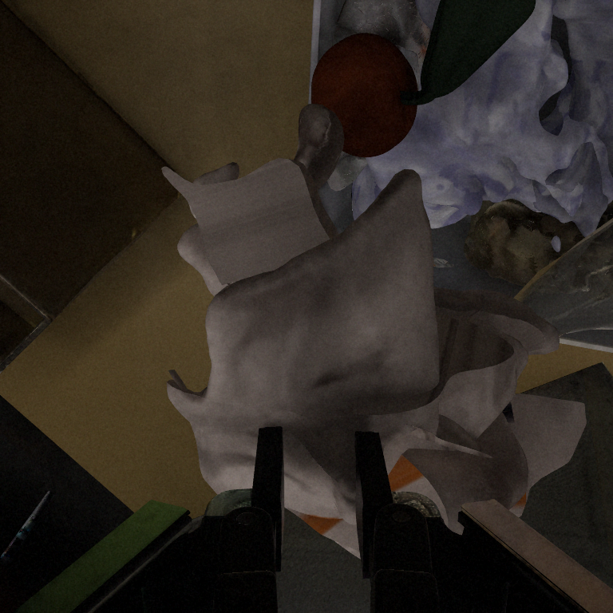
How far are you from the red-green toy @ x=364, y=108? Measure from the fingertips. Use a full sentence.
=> Measured at the fingertips, my distance to the red-green toy @ x=364, y=108 is 278 millimetres.
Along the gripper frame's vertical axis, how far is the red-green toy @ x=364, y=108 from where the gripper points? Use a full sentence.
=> The up/down move of the end effector in its own frame that lines it up with the red-green toy @ x=364, y=108 is 86 millimetres up.
